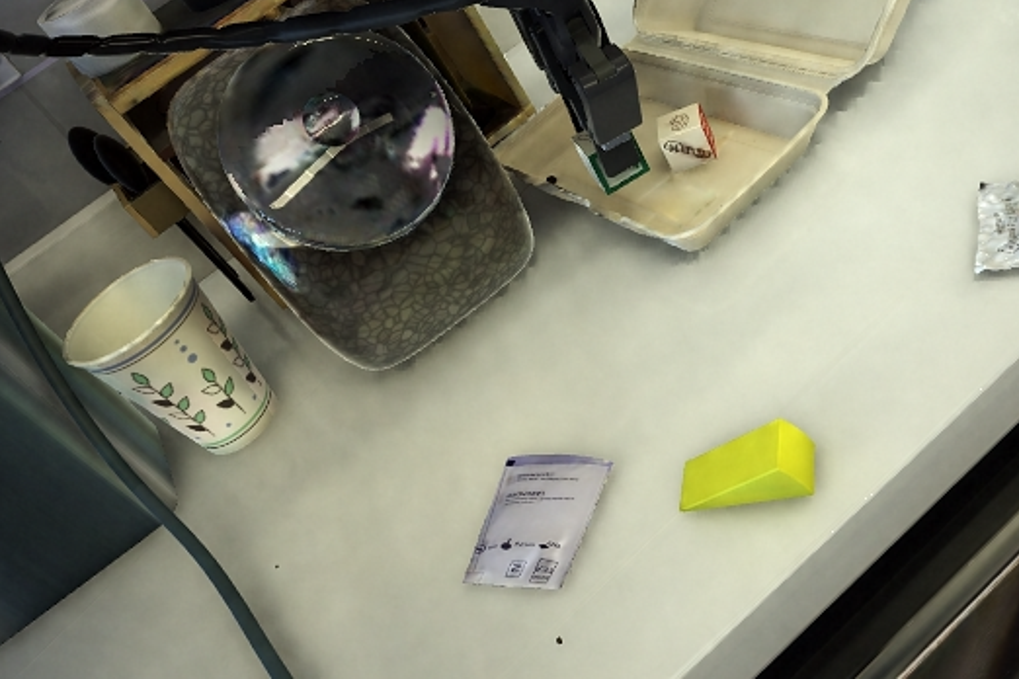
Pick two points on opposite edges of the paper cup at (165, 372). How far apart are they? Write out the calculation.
Physical size ≈ 13.0 cm
Endpoints: (109, 285), (219, 454)
Apparent size = √((219 − 109)² + (454 − 285)²) = 202 px
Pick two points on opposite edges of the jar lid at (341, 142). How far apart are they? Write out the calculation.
Physical size ≈ 12.7 cm
Endpoints: (220, 160), (452, 126)
Apparent size = √((452 − 220)² + (160 − 126)²) = 234 px
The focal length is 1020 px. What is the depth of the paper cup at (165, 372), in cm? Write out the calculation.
Depth = focal length × physical size / apparent size = 1020 × 13.0 / 202 = 65.6 cm
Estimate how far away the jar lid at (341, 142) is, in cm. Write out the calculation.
Depth = focal length × physical size / apparent size = 1020 × 12.7 / 234 = 55.4 cm
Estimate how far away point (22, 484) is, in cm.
59.7
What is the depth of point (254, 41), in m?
0.454
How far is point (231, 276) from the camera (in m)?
0.776
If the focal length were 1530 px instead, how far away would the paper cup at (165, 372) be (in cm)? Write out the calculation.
Depth = focal length × physical size / apparent size = 1530 × 13.0 / 202 = 98.5 cm
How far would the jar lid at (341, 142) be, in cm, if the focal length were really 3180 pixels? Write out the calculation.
Depth = focal length × physical size / apparent size = 3180 × 12.7 / 234 = 172.6 cm
